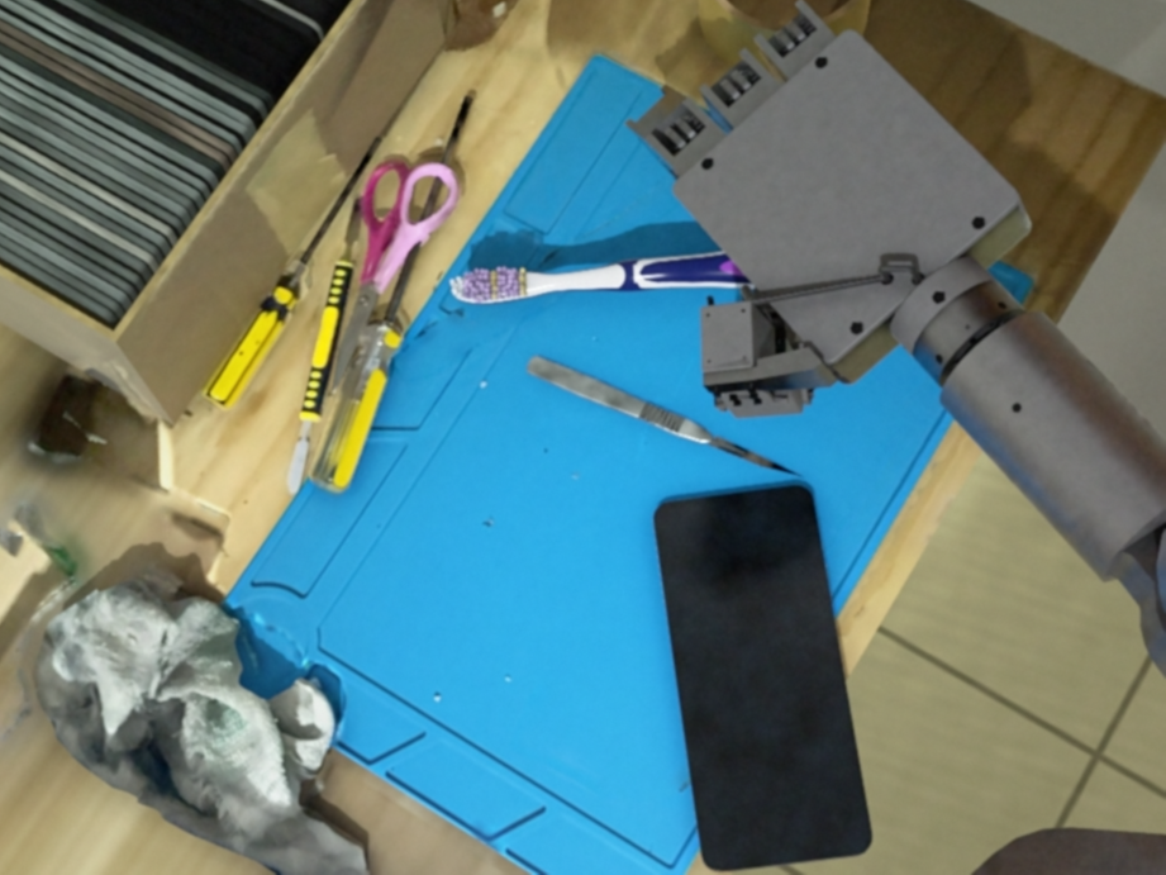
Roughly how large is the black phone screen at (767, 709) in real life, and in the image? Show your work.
True size ≈ 16.2 cm
Endpoints: (736, 492), (789, 864)
Size in the image = √((789 - 736)² + (864 - 492)²) = 376 px
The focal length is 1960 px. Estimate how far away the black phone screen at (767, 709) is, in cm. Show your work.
Distance from the camera = focal length × true size / size in the image = 1960 × 16.2 / 376 = 84.4 cm
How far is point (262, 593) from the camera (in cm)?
87.5
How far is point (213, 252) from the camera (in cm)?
85.5
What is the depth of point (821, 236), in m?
0.745
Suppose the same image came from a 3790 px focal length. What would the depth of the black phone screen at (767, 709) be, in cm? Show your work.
Distance from the camera = focal length × true size / size in the image = 3790 × 16.2 / 376 = 163.3 cm
